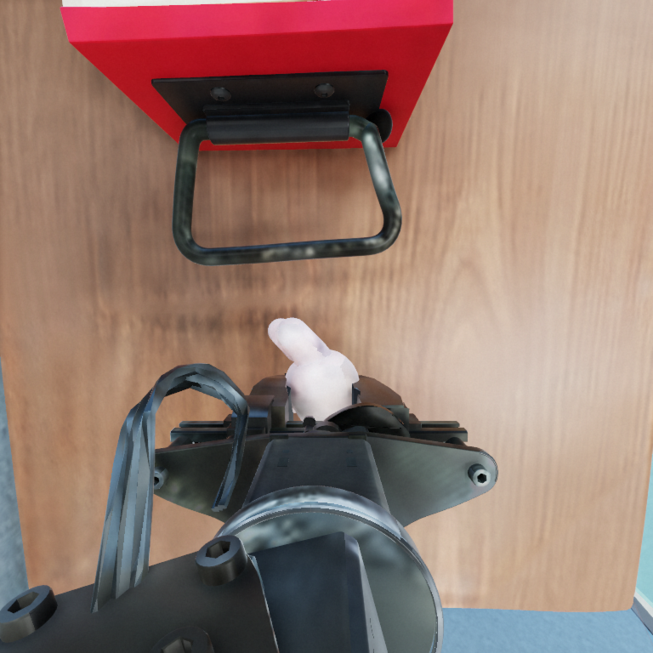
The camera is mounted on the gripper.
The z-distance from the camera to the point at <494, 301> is 192 millimetres.
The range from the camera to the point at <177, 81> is 117 millimetres.
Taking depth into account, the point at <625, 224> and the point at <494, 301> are 83 millimetres apart.
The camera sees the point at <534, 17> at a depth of 174 millimetres.
